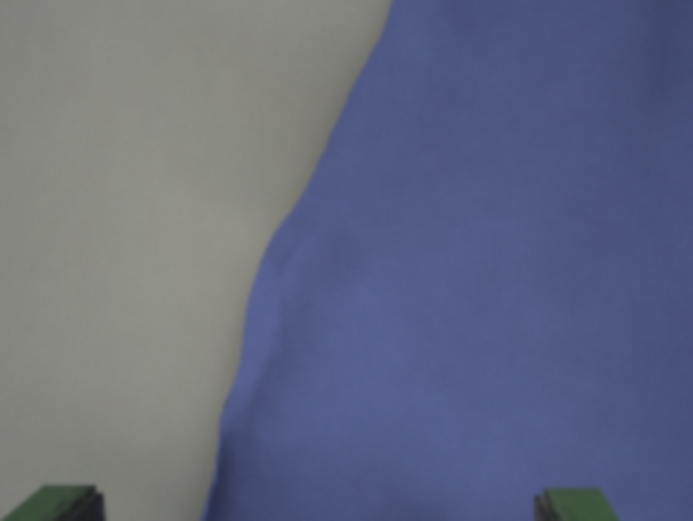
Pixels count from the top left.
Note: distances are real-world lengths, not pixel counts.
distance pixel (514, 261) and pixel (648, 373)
That's roughly 48 mm.
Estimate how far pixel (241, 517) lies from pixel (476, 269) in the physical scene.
approx 96 mm
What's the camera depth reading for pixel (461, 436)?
It's roughly 154 mm from the lens.
